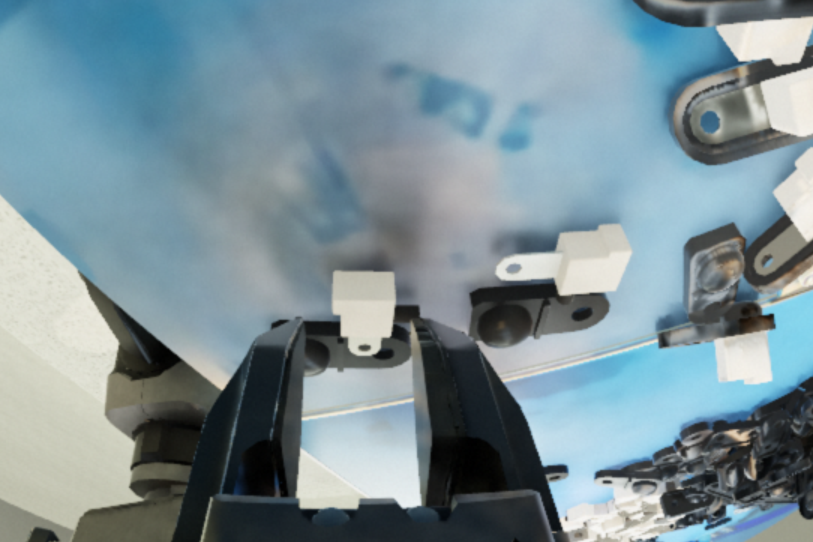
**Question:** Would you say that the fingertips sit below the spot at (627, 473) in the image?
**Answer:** No.

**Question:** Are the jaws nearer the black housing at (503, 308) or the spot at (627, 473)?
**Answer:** The black housing at (503, 308) is nearest.

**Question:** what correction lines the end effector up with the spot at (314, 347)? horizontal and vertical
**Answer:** Roughly 1.3 centimetres left and 1.7 centimetres down.

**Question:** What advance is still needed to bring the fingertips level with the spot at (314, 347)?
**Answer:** About 1.3 centimetres, forward only.

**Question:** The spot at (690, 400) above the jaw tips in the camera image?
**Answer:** No.

